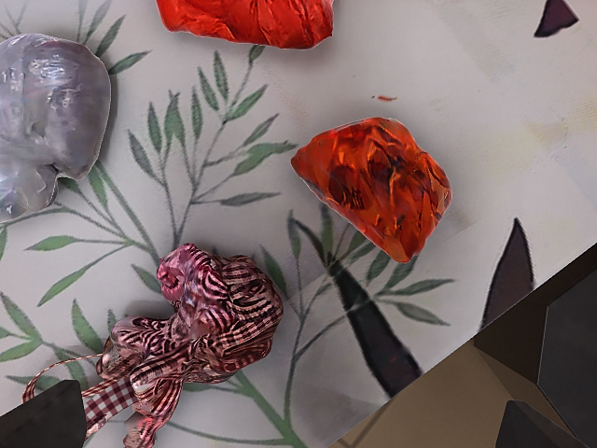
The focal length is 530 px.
distance from camera to pixel (x=22, y=251):
23.6 centimetres
distance from camera to pixel (x=289, y=366):
23.6 centimetres
distance from camera to pixel (x=40, y=369):
23.5 centimetres
